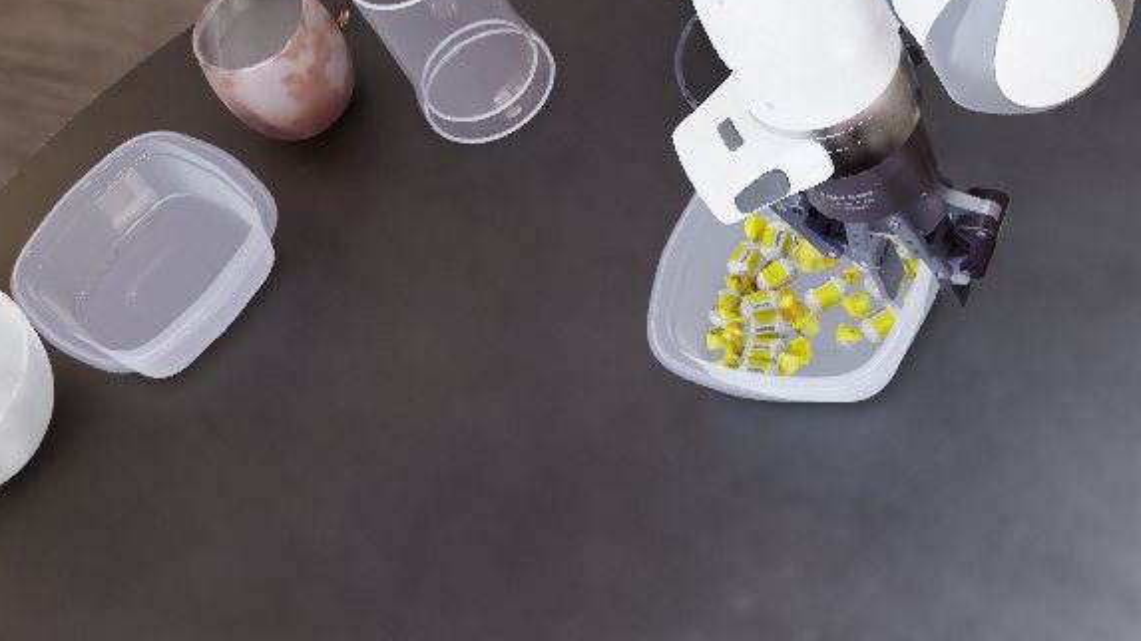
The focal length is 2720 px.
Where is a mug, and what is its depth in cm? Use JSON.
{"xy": [309, 66], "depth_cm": 185.9}
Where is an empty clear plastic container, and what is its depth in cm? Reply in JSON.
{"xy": [152, 267], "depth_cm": 191.6}
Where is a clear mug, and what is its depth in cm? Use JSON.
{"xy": [447, 50], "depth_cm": 178.7}
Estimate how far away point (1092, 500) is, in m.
1.522
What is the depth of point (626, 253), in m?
1.754
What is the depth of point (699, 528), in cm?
161.6
